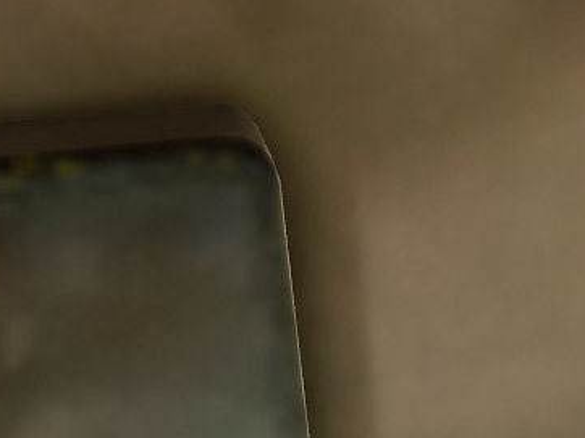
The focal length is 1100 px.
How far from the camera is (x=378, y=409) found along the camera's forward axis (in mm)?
127

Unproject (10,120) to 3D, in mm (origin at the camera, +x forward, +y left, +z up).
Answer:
(108, 28, 10)

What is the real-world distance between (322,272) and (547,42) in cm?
3.4

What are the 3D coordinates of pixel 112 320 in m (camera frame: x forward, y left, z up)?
(0.102, 0.017, -0.009)

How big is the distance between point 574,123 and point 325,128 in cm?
2.7

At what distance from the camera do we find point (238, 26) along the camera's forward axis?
0.109 meters

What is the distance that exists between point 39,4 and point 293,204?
34 mm

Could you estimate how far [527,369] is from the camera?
0.129 m

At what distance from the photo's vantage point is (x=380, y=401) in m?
0.127

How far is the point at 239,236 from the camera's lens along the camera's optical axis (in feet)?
0.332

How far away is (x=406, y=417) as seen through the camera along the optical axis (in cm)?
12.8

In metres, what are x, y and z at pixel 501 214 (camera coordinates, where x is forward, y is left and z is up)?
(0.121, -0.023, 0.001)

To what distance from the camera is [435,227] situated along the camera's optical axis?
0.120 metres

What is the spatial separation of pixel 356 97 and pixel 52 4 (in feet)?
0.106

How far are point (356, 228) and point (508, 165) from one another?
0.018 meters

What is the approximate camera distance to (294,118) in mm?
113

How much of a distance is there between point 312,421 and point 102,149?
0.045 metres

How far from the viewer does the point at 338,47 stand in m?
0.111
